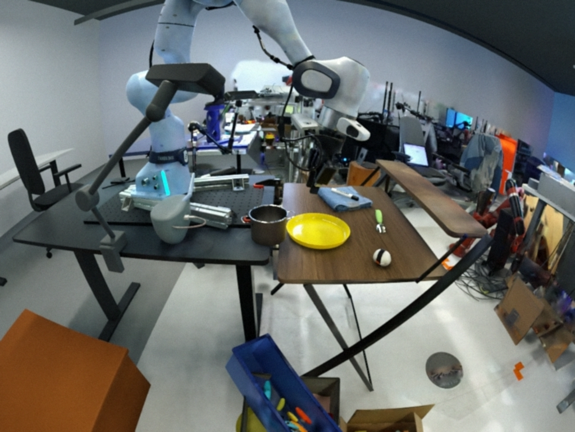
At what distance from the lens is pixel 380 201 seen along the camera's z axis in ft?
3.160

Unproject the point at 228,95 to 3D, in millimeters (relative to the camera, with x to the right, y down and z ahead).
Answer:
(-248, -506, 965)

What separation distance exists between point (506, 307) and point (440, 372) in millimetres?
714

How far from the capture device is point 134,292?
1309 millimetres

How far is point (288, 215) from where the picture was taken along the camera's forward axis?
0.833 m

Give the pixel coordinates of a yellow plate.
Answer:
[324, 228]

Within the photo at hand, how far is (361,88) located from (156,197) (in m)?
0.643

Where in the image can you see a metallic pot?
[270,223]

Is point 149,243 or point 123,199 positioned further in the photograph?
point 123,199

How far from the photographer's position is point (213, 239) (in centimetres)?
63.0

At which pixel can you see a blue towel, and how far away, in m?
(329, 197), 0.915 m

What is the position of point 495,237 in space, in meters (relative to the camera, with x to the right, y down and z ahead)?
(1.607, 0.163, 1.485)

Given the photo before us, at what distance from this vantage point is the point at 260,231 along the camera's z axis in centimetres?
59.3

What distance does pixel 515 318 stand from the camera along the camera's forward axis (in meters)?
1.014

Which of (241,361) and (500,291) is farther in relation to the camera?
(500,291)

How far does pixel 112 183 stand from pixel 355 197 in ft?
3.526

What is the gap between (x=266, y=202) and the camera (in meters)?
0.842

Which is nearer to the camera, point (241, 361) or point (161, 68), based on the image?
point (161, 68)

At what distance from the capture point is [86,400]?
18.83 inches

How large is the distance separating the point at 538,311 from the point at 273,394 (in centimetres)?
144.6
